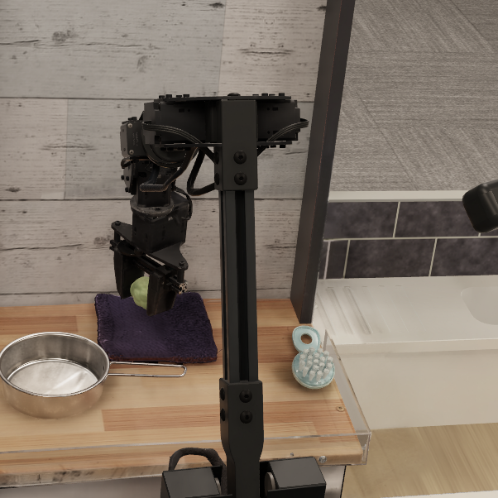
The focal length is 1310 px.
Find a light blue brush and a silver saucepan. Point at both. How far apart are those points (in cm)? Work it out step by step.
Light blue brush: pixel (314, 374), depth: about 123.2 cm
Silver saucepan: pixel (79, 375), depth: about 120.7 cm
Gap in the image plane: about 21.7 cm
Depth gap = 123.2 - 120.7 = 2.5 cm
Total distance = sqrt(gap in the image plane^2 + depth gap^2) = sqrt(21.7^2 + 2.5^2) = 21.8 cm
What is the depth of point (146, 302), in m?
1.225
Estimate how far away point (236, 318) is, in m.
0.874
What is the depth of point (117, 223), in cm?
123.8
